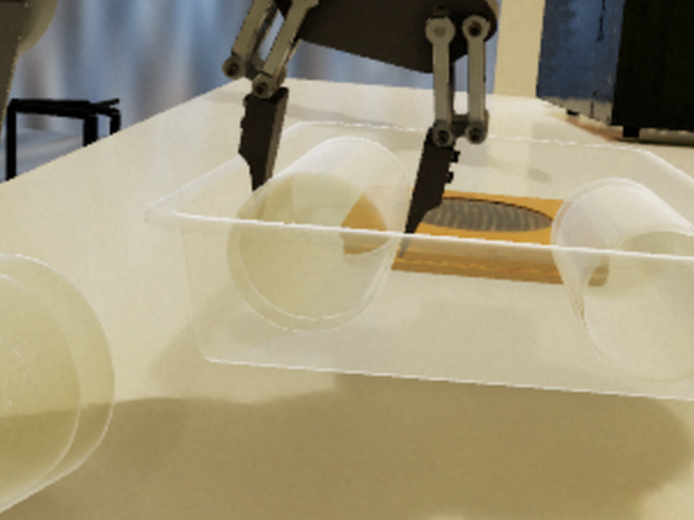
> How much farther away does point 631,108 sit than point 374,35? Reply in plain English.
Point 631,108 is farther by 83.0 centimeters.
> How much farther away does point 660,117 sit than the clear plastic tray at 507,321? Reply in plain English.
Point 660,117 is farther by 84.9 centimeters.
> How much farther away does the microwave oven at 605,8 sit than point 287,40? Reply in plain English.
The microwave oven at 605,8 is farther by 87.2 centimeters.
